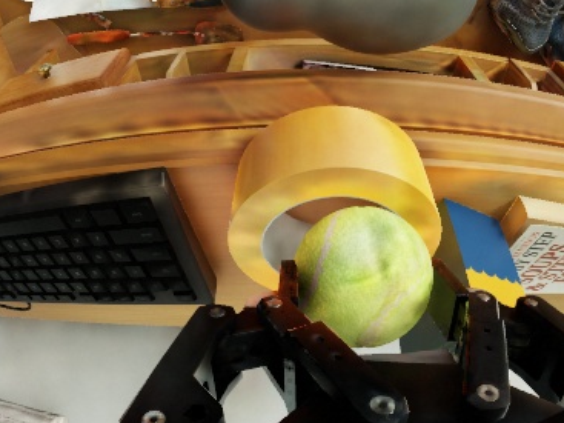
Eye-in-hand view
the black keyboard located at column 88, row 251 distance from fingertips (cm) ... 19
